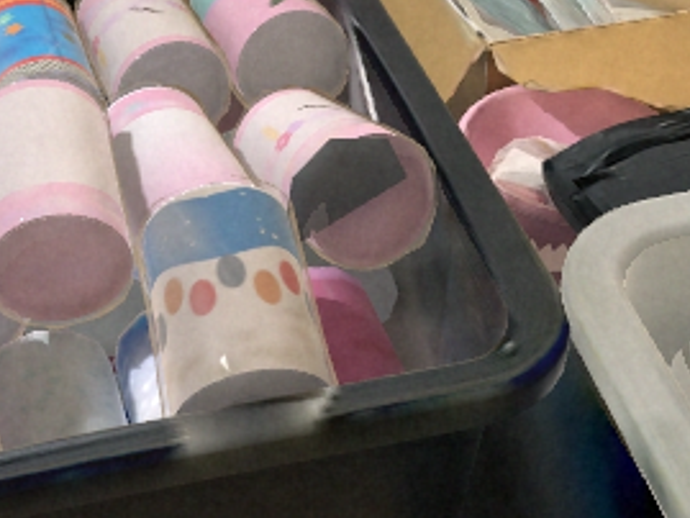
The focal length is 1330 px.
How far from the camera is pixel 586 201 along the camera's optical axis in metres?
0.99

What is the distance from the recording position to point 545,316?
0.57 meters

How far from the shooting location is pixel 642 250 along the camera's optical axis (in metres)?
0.60

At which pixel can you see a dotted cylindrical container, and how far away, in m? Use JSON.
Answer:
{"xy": [262, 337], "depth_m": 0.535}

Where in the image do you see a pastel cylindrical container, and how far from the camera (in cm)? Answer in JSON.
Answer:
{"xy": [29, 155], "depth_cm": 60.9}

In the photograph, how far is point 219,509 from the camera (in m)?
0.59

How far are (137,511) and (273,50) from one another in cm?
29.6

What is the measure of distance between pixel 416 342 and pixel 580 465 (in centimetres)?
12.0

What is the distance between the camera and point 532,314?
1.891 ft

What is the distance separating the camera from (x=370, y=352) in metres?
0.63

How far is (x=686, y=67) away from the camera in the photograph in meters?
1.10

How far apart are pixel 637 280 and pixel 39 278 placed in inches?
10.71

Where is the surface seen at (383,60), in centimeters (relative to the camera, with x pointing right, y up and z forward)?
(2.1, 10.7, 72.5)

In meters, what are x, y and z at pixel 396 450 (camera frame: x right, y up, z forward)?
(0.023, -0.085, 0.592)

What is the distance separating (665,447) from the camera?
0.50 m
